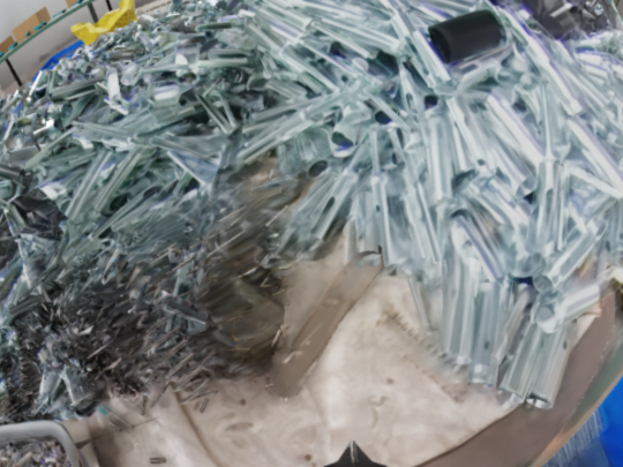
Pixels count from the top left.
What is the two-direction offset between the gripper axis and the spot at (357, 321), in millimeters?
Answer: You'd move 6 mm right and 51 mm up.
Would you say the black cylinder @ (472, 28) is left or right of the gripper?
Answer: Hmm, right.
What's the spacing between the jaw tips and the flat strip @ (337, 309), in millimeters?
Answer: The flat strip @ (337, 309) is 96 mm away.
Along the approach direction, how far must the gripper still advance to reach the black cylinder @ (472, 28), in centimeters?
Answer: Roughly 1.4 cm.
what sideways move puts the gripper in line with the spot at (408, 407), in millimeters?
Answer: About 38 mm right.
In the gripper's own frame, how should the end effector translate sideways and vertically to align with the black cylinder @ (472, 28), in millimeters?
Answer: Shift 87 mm right and 254 mm up.
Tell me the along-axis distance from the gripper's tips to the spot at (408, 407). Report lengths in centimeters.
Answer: Still 4.7 cm.
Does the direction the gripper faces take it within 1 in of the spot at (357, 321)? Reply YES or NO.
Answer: NO.
